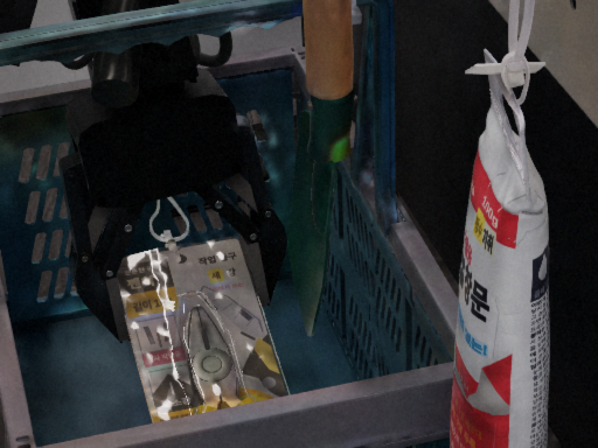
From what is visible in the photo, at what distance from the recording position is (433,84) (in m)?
0.962

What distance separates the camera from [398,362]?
0.814 meters

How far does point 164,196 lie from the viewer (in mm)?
847

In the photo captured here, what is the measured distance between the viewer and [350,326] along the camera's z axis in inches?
35.81

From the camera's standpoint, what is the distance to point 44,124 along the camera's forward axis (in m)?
0.904

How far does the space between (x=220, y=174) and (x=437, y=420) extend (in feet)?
0.688

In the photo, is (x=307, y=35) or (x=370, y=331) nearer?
(x=307, y=35)

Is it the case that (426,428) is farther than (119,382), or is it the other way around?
(119,382)

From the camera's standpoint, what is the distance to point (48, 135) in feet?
2.979

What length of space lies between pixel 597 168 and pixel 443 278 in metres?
0.086

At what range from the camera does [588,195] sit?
77.1 cm

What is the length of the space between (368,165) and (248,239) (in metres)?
0.093

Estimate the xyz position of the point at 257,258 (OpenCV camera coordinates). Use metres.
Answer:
(-0.022, 0.018, 0.885)

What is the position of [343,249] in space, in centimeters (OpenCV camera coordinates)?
(2.4, 1.3, 89.4)

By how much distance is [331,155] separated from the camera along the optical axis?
65.7cm

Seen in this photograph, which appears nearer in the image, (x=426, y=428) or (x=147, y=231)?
(x=426, y=428)

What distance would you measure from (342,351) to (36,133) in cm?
20.8
